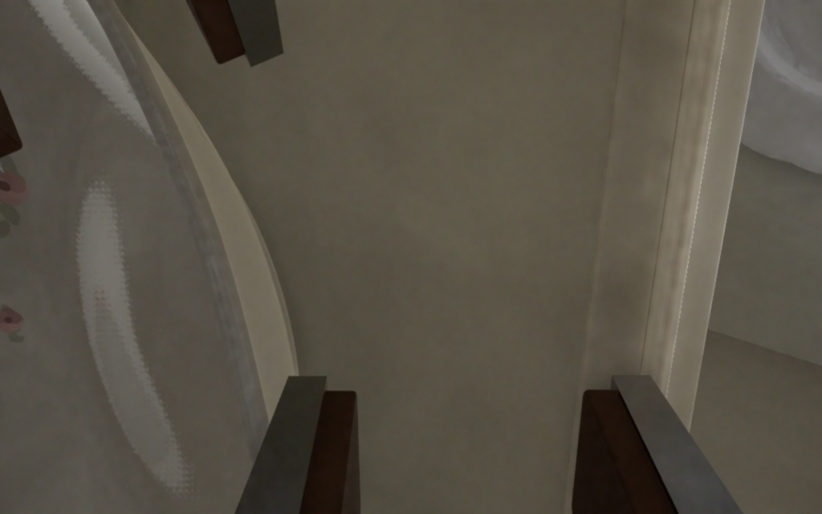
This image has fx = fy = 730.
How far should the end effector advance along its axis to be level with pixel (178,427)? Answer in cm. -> 8.8
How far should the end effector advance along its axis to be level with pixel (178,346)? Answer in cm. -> 8.7
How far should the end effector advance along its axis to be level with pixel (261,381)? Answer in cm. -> 1.8
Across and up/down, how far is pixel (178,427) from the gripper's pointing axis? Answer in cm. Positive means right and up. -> (-6.2, -6.0)
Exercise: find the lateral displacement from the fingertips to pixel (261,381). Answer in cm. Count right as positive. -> -2.5
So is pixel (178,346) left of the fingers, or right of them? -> left
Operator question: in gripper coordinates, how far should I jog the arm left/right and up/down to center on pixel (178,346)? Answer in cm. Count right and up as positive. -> (-5.9, -3.7)
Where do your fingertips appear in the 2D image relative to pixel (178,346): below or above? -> below
